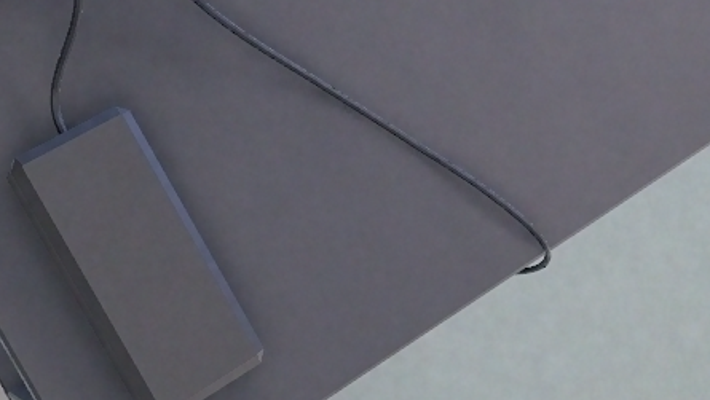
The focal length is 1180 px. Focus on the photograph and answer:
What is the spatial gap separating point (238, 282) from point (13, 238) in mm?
112

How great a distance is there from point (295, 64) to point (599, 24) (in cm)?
19.2

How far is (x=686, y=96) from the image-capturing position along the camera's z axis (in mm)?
701

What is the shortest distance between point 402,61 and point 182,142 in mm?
131

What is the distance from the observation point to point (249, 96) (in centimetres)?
60.6

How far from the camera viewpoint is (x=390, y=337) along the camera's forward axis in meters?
0.620

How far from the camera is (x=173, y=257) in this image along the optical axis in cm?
54.8

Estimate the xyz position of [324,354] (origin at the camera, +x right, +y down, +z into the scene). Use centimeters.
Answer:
(-1.6, 7.9, 60.7)

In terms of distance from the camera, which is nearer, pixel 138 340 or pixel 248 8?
pixel 138 340

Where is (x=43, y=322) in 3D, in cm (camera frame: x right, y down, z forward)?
(-14.8, 5.8, 55.9)

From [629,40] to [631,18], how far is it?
0.045ft

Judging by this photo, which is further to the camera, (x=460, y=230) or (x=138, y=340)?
(x=460, y=230)

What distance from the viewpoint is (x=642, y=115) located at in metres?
0.689

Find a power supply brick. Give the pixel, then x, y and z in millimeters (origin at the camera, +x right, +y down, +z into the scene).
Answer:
(134, 231), at (-102, 15, 543)

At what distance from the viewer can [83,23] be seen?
0.580m

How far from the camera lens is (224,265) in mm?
593

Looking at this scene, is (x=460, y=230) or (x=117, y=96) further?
(x=460, y=230)

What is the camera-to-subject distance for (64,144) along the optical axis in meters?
0.536
